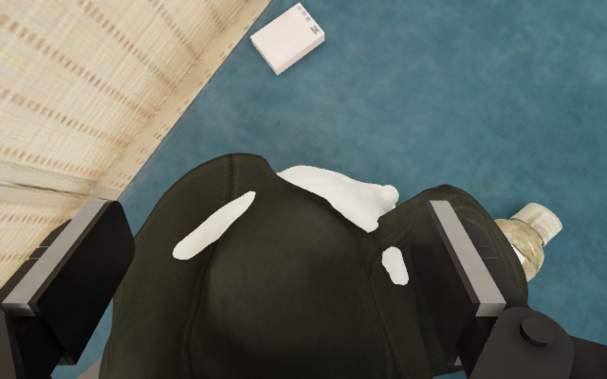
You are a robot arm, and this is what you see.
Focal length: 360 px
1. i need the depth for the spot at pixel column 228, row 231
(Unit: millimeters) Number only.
147
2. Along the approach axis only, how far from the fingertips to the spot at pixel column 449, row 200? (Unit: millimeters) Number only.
74
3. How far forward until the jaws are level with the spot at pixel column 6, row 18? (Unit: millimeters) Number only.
301
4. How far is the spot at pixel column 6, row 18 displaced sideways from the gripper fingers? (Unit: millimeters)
left: 286
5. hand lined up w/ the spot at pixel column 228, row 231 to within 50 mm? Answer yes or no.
yes
